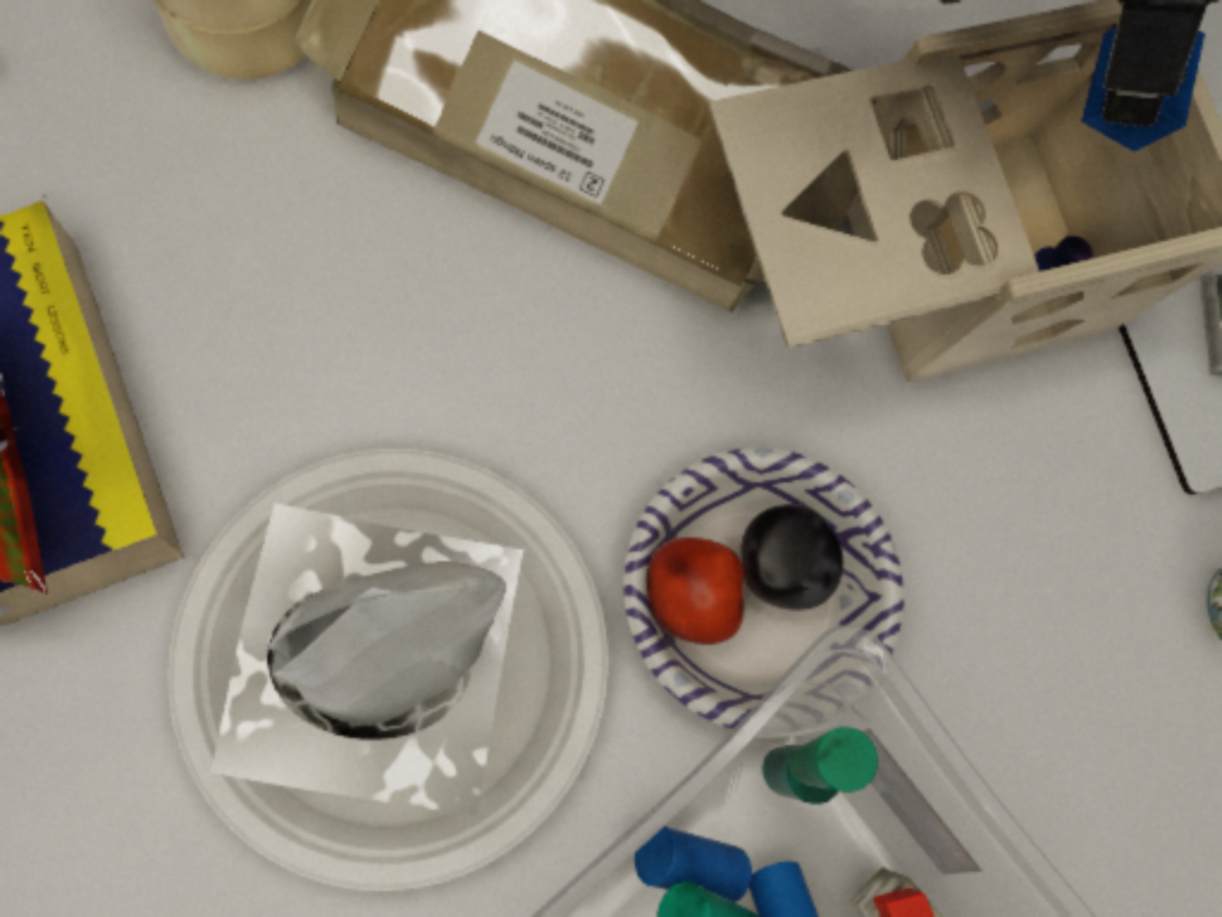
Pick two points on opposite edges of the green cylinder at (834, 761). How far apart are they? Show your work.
Actual span ~ 2.8 cm
Edge pixels: (821, 735), (849, 792)
Span in pixels = sqrt((849 - 821)**2 + (792 - 735)**2) = 64 px
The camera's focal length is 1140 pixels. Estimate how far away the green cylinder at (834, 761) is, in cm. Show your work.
Distance from the camera = focal length * actual span / span in pixels = 1140 * 2.8 / 64 = 49.9 cm
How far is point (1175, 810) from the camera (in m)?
0.637
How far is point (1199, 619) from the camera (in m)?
0.663
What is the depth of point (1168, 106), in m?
0.496
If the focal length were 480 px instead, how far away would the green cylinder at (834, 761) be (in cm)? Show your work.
Distance from the camera = focal length * actual span / span in pixels = 480 * 2.8 / 64 = 21.0 cm
